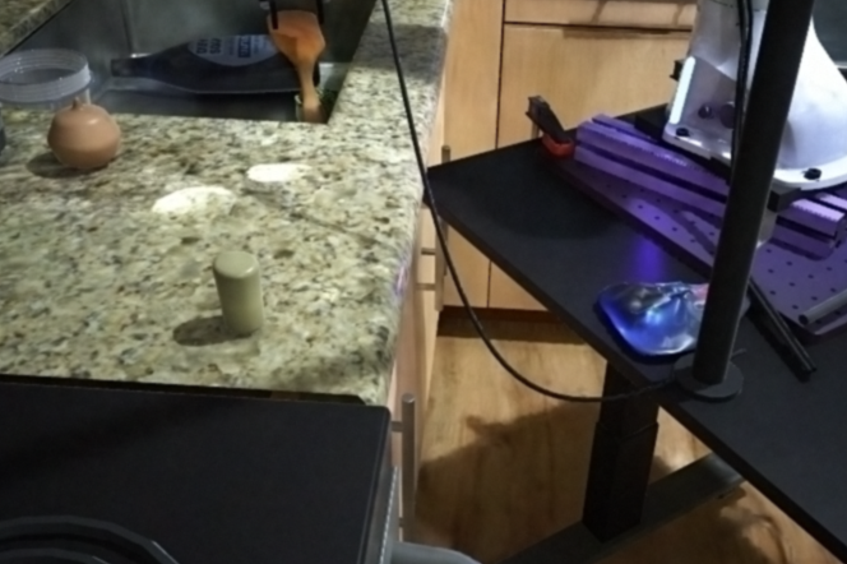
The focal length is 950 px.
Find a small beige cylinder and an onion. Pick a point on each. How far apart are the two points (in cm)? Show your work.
Small beige cylinder: at (234, 272), depth ≈ 59.0 cm
Onion: at (87, 125), depth ≈ 77.2 cm
Difference in the image plane ≈ 20.1 cm
Depth difference = 77.2 - 59.0 = 18.2 cm
Total distance = sqrt(difference in the image plane^2 + depth difference^2) = sqrt(20.1^2 + 18.2^2) = 27.1 cm
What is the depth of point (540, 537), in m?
1.555
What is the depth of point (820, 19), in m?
1.780
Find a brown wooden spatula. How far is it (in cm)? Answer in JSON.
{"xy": [302, 26], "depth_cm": 133.1}
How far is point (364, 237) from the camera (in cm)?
71.9
